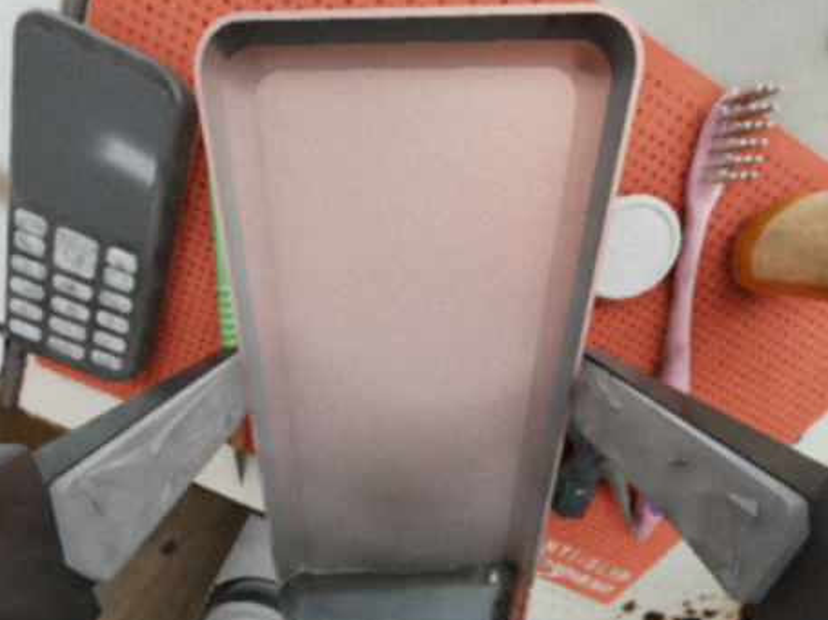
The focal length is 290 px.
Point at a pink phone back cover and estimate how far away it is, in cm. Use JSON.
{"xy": [346, 219], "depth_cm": 6.0}
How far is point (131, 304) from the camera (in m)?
0.102
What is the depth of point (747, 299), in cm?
10.7
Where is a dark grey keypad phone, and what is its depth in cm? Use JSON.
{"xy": [71, 91], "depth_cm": 8.3}
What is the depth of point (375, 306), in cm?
6.5
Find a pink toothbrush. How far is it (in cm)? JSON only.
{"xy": [717, 139], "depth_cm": 8.9}
